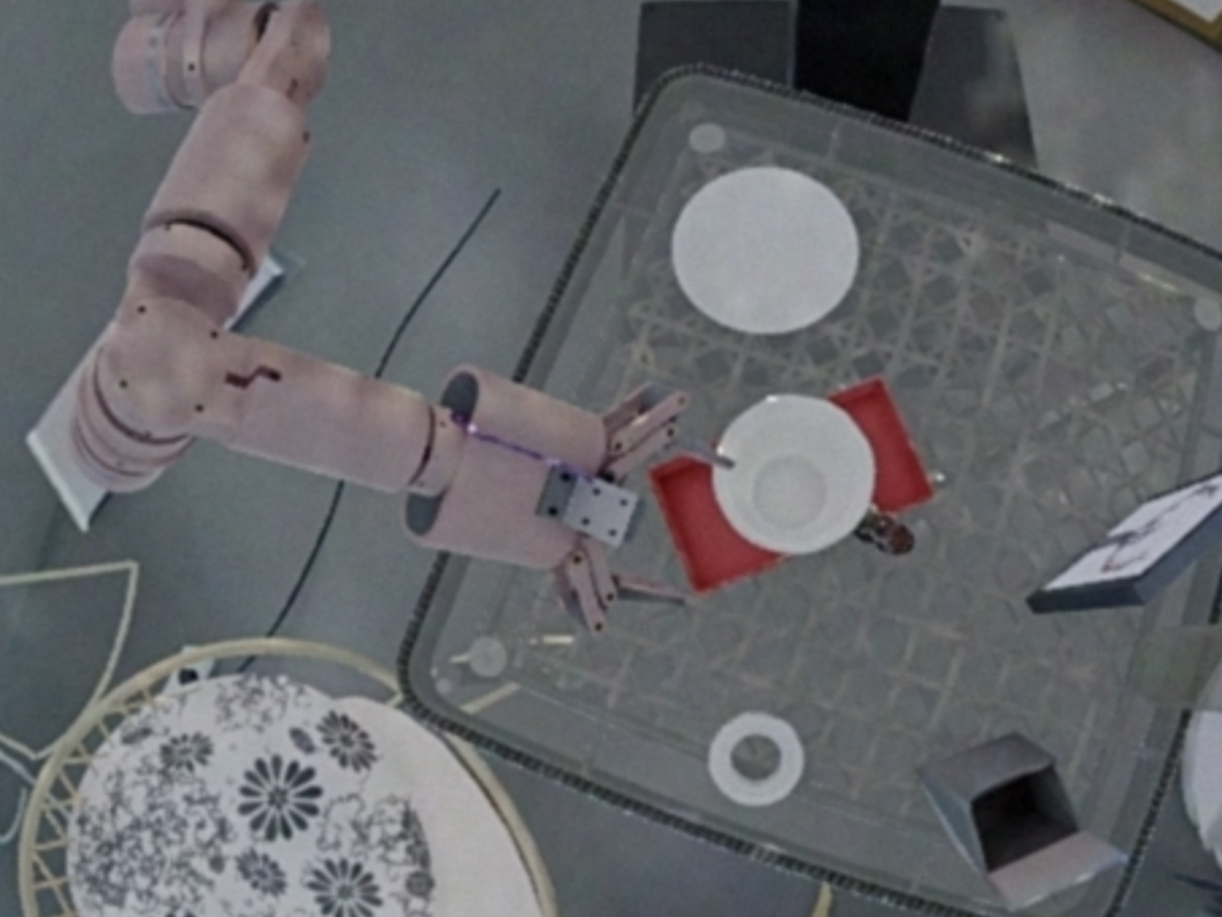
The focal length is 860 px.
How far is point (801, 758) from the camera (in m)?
0.60
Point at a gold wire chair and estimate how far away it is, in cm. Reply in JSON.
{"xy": [28, 829], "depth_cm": 58.1}
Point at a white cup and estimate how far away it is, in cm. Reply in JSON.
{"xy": [804, 455], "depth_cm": 65.5}
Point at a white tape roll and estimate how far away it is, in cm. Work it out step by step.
Pixel: (790, 742)
Edge pixels: (715, 738), (797, 779)
Apparent span = √((797 - 715)² + (779 - 738)²) = 92 px
Real span ≈ 6.7 cm
Distance = focal length × real span / apparent span = 860 × 6.7 / 92 = 62.6 cm
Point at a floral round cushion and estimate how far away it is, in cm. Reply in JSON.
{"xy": [263, 915], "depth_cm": 74.0}
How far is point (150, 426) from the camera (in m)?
0.29
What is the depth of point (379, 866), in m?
0.81
